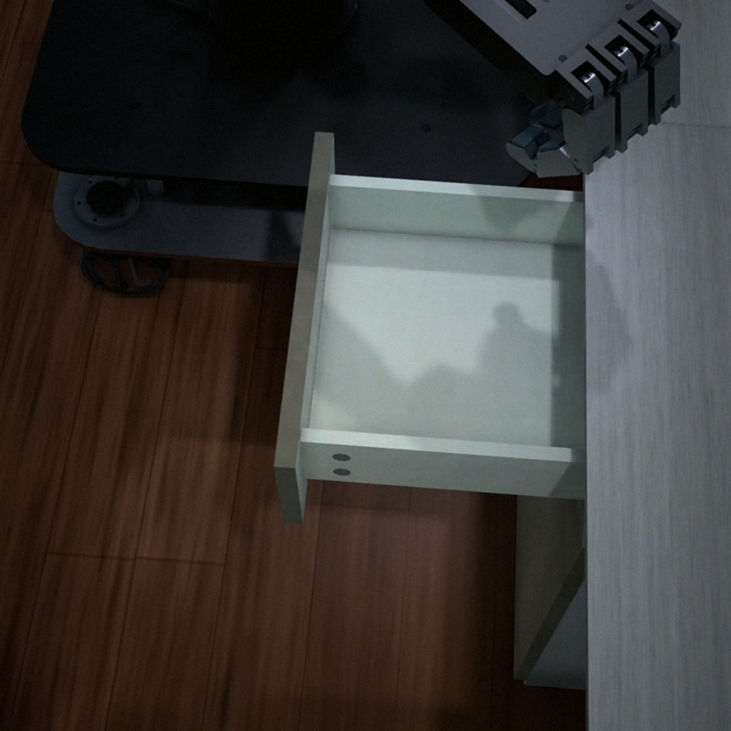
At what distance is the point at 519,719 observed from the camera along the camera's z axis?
1.509 metres

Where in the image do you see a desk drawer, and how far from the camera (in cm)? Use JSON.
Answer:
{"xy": [400, 389], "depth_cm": 104.1}

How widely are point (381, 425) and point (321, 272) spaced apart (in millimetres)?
145

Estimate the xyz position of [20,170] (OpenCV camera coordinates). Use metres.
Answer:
(-0.558, -0.315, 1.902)

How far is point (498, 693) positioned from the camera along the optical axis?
1524mm

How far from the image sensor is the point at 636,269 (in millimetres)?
963

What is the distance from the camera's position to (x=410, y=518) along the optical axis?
5.359 ft

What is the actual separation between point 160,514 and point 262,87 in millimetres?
599

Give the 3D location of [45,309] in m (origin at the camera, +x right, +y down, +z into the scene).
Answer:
(-0.485, -0.084, 1.782)

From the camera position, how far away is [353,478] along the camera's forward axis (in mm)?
1004

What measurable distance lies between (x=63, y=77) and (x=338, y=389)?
2.201 feet

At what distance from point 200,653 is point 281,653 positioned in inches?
4.16

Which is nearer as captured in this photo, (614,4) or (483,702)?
(614,4)

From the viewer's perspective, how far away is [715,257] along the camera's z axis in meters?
0.969

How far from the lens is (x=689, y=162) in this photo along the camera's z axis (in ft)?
3.326

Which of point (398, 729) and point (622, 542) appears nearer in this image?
point (622, 542)

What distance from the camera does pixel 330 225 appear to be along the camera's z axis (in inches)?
43.73

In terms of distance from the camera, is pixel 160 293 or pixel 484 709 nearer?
pixel 484 709
